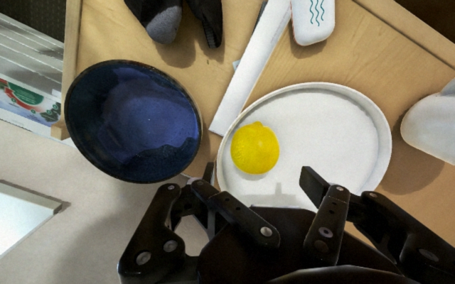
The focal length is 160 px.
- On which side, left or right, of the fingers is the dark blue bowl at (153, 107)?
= left
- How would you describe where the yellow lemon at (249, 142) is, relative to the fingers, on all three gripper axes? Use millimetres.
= 4 to the left / 19 up / 28 forward
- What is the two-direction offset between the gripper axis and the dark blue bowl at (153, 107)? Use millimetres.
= 156 to the left / 53 up
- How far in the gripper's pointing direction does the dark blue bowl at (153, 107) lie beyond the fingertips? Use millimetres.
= 116
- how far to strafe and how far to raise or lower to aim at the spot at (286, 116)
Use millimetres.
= 56 to the right / 43 up
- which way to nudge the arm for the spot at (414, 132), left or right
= right
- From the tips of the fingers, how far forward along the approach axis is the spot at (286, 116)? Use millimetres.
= 77
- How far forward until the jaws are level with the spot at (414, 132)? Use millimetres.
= 51
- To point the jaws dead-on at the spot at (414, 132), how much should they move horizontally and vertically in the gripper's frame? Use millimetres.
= 216 to the right / 26 up
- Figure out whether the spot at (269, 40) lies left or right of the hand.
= right
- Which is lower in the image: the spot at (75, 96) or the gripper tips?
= the gripper tips
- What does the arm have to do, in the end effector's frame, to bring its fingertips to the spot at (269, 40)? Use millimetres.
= 28 to the right / 145 up / 97 forward
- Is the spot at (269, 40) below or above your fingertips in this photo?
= above
